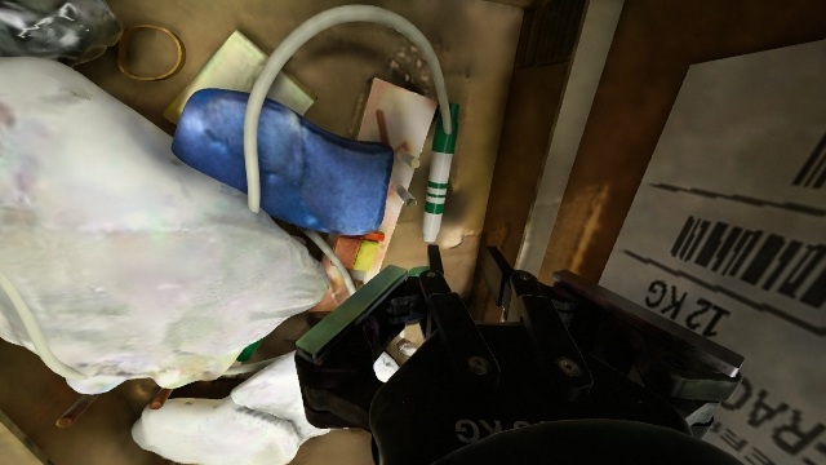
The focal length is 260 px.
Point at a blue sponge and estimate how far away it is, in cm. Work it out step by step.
Position in the image: (300, 185)
Edge pixels: (301, 225), (332, 133)
Apparent span = √((332 - 301)² + (225 - 133)²) = 97 px
Real span ≈ 6.5 cm
Depth = focal length × real span / apparent span = 260 × 6.5 / 97 = 17.4 cm
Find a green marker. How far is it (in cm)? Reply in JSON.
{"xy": [439, 158], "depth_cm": 21.2}
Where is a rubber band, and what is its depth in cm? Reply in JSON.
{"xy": [123, 58], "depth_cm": 14.9}
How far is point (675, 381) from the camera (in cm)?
7.6
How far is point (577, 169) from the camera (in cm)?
16.2
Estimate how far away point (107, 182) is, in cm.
11.1
